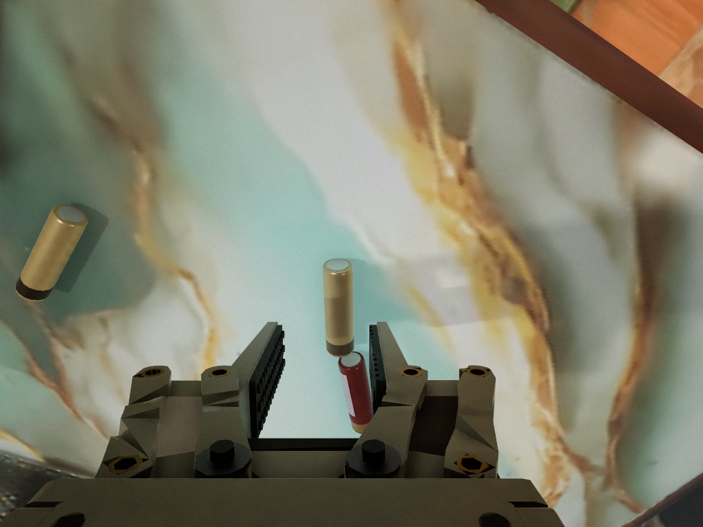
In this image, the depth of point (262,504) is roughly 70 millimetres.
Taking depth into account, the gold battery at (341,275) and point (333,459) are 110 millimetres apart.
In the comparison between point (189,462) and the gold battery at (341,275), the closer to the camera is point (189,462).
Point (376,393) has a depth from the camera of 139 millimetres.
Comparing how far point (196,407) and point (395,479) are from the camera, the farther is point (196,407).
